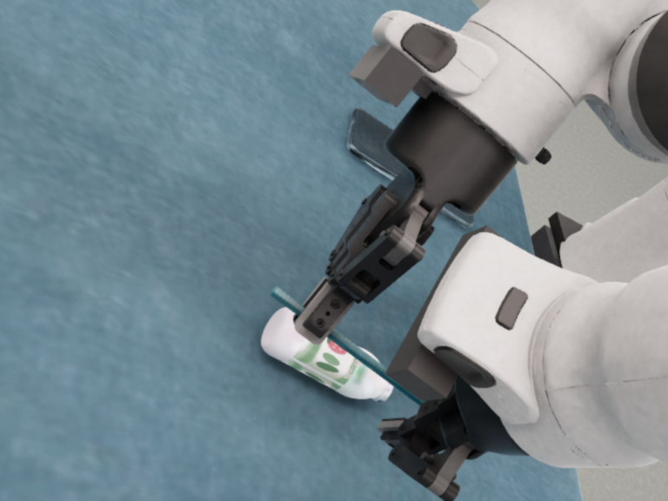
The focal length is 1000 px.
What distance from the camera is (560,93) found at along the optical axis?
0.602m

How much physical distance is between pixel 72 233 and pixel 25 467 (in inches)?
7.45

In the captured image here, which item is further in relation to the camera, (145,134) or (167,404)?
(145,134)

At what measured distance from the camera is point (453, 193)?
61.1cm

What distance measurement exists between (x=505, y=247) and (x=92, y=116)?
432mm

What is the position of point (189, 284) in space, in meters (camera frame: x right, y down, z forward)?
(-0.109, 0.026, 0.760)

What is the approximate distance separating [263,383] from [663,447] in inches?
15.27

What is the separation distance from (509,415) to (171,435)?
272 mm

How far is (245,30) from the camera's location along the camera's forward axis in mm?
1019

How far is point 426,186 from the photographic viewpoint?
0.608 m

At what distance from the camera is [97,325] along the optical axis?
2.247ft

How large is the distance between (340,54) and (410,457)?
628 mm

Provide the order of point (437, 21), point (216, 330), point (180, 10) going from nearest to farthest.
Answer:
1. point (216, 330)
2. point (180, 10)
3. point (437, 21)

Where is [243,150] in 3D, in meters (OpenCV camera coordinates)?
(-0.081, -0.089, 0.900)

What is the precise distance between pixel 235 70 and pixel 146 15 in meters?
0.097

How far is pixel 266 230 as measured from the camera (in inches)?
33.61

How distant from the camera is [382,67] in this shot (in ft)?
1.912

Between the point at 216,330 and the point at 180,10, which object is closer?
the point at 216,330

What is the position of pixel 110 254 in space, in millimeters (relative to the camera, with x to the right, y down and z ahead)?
(-162, 3, 730)

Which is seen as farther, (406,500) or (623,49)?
(406,500)

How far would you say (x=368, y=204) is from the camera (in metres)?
0.653

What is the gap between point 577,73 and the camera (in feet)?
1.982

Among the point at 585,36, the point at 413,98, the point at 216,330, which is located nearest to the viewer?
the point at 585,36
